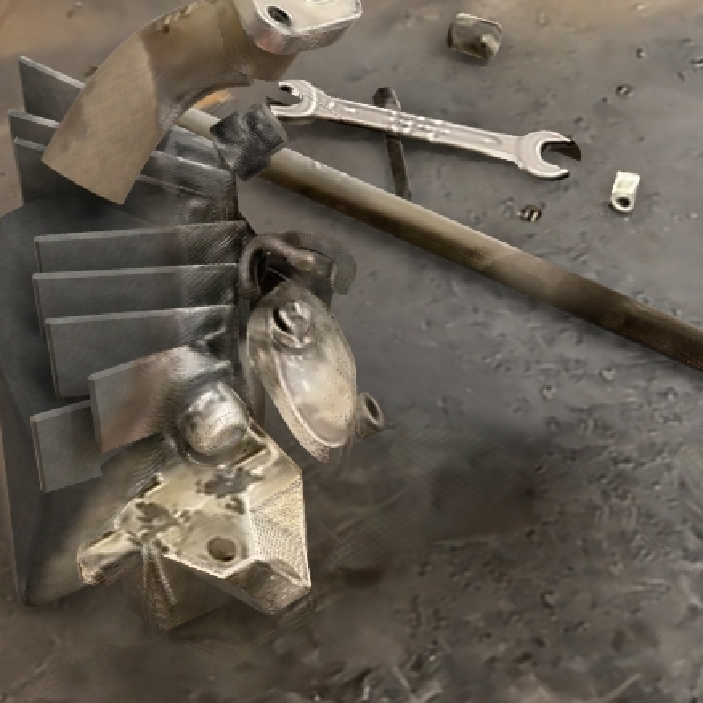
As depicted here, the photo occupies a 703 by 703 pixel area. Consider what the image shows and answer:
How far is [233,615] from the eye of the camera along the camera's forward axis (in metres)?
0.966

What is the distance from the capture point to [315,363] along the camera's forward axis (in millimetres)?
943

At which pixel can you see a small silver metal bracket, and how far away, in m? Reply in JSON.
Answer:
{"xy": [621, 206], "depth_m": 1.082}

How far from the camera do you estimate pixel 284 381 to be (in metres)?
0.934

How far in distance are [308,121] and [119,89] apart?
7.99 inches

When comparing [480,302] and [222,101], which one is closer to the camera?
[480,302]

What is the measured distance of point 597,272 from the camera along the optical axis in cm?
106.6

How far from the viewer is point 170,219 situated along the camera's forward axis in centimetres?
94.1

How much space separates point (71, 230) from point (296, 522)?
11.2 centimetres

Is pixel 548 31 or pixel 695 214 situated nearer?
pixel 695 214

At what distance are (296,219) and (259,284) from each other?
0.440 feet

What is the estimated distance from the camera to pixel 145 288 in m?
0.927

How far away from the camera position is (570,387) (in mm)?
1029

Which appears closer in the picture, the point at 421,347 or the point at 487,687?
the point at 487,687

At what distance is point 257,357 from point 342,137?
7.82 inches

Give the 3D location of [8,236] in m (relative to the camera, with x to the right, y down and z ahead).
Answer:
(-0.100, -0.034, 0.930)

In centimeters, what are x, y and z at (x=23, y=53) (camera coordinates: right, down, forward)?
(-11.9, -10.8, 115.2)

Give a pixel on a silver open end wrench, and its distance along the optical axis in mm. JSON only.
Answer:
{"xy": [355, 116], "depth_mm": 1110}

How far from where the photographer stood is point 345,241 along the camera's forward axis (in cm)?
107.9
